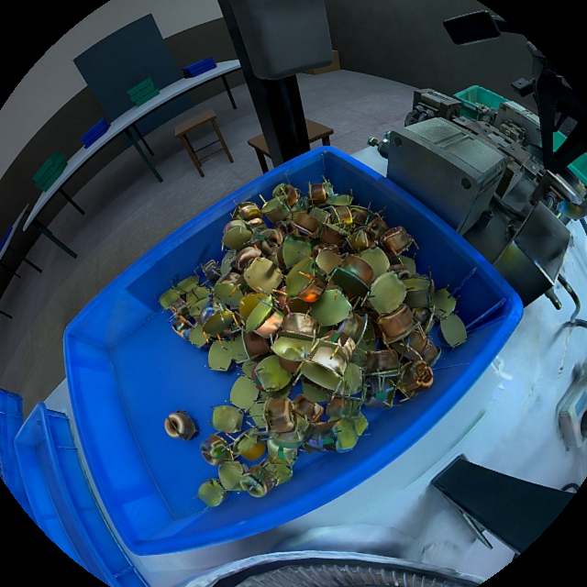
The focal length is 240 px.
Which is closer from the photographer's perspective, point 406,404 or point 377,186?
point 406,404

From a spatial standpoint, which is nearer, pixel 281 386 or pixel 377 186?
pixel 281 386

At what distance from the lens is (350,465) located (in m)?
0.125

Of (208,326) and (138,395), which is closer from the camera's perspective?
(208,326)

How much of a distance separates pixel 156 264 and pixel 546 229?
415 mm

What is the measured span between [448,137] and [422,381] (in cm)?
21.9

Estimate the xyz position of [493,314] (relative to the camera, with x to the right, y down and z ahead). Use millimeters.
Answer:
(182, 19, 162)

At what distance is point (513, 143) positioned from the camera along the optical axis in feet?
0.629

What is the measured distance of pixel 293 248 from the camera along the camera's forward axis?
19.1cm

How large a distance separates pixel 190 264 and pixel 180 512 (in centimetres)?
30.2

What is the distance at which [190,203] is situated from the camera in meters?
1.577

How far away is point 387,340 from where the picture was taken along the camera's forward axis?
165 millimetres

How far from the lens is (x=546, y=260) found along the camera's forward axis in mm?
119

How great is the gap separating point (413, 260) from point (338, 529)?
0.948 ft

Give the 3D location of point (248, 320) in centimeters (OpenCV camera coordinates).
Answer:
(-3.6, 2.2, 18.6)

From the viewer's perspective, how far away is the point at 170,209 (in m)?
1.608

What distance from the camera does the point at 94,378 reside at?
21.8 cm

